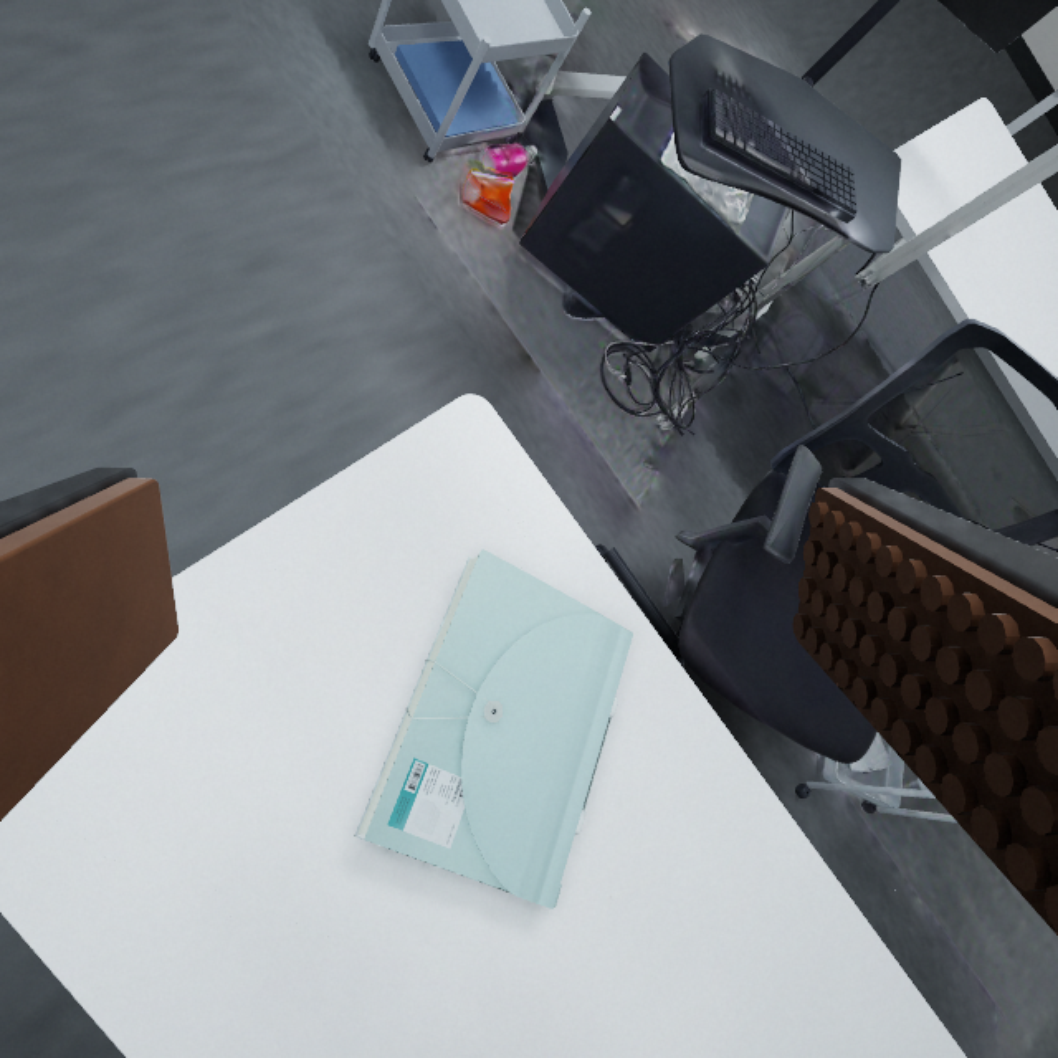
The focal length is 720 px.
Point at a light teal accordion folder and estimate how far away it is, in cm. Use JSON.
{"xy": [457, 777], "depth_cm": 77.7}
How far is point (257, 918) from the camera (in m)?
0.689
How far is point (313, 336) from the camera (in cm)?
171.3
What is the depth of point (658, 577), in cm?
201.1
